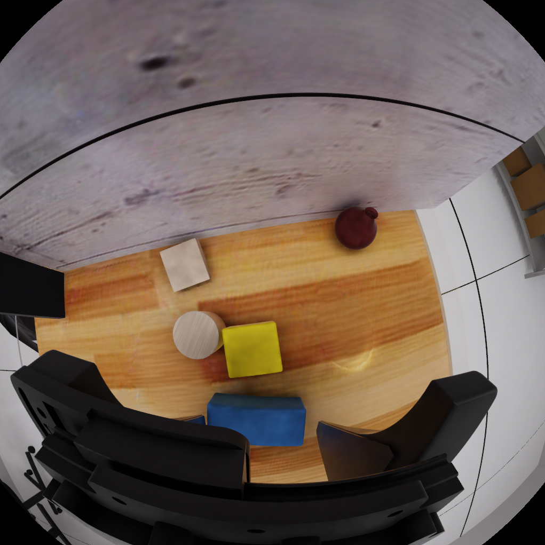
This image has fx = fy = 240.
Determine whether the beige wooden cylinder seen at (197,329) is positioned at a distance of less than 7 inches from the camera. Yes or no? Yes.
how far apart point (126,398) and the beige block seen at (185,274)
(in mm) 121
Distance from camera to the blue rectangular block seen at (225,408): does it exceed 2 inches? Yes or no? Yes.
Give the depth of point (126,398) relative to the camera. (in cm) 15.3
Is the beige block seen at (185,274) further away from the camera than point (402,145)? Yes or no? Yes.
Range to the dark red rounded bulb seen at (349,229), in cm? 15.3
